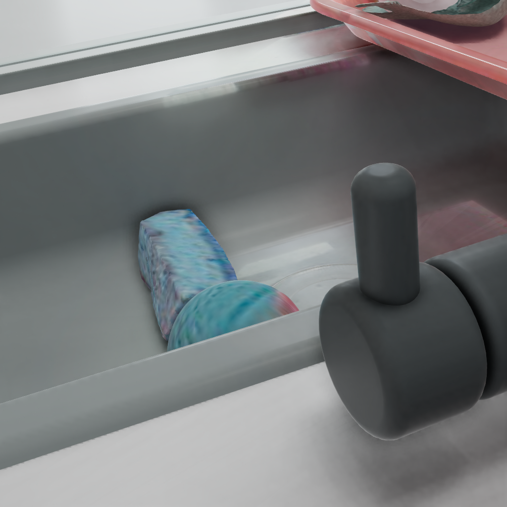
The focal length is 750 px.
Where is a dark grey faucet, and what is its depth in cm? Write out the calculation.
Location: (411, 355)
Endpoints: (353, 223), (433, 424)
Size in pixels = √((433 - 353)² + (424 - 223)²) = 216 px
Physical size ≈ 3.2 cm
Distance from the camera = focal length · physical size / size in pixels = 750 · 3.2 / 216 = 11.1 cm
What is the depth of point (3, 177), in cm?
27.8
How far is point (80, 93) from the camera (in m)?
0.32
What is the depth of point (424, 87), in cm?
32.9
